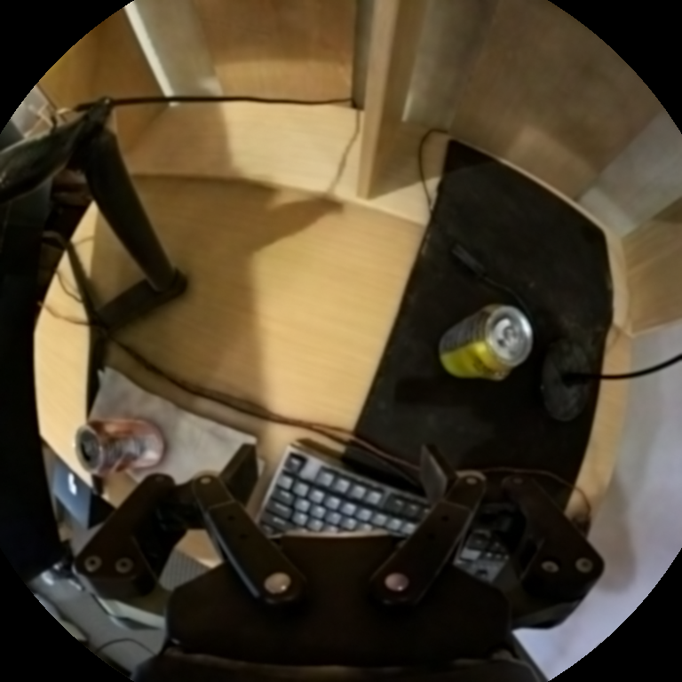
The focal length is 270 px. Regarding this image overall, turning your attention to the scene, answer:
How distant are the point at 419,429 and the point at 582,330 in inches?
13.46

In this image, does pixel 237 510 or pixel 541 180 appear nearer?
pixel 237 510

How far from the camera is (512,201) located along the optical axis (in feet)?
1.19

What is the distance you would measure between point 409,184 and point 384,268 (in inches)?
5.95

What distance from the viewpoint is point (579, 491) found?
11.45 inches

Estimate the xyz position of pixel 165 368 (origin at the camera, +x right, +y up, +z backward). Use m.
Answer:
(-0.242, -0.039, -0.325)

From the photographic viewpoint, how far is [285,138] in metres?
0.38

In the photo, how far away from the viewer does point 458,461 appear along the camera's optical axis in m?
0.31

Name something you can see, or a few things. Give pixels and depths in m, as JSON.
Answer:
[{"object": "pink can", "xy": [94, 446], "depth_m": 0.190}, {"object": "black desk lamp", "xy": [571, 389], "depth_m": 0.305}, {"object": "yellow can", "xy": [496, 340], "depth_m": 0.219}]

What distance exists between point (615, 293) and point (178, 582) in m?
2.03

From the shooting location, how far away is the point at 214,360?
1.078 ft

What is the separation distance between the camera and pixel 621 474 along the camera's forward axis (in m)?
0.44

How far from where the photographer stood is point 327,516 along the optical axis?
0.27 m

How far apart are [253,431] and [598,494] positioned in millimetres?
614

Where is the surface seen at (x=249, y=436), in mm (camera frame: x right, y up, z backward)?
(-109, -114, -303)

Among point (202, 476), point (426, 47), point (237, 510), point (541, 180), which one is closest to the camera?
point (237, 510)

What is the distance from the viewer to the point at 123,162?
141 millimetres

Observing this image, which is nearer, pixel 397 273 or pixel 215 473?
pixel 215 473
